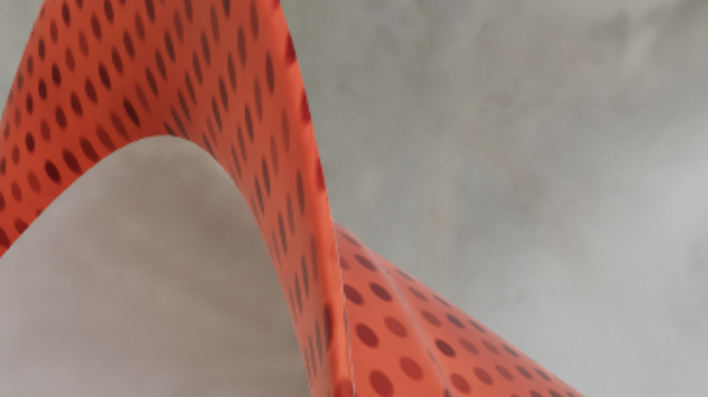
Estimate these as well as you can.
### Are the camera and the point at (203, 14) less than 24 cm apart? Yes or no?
yes

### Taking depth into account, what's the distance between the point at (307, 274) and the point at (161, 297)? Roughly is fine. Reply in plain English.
distance from the point at (307, 274) to the point at (161, 297) is roughly 16 cm

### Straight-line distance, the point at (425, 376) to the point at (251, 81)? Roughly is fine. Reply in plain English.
The straight-line distance between the point at (425, 376) and the point at (251, 81) is 5 cm.

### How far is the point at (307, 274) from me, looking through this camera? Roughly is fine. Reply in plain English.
Judging by eye, the point at (307, 274) is 13 cm from the camera.

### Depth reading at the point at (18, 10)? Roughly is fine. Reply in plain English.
In camera coordinates, the point at (18, 10) has a depth of 49 cm.

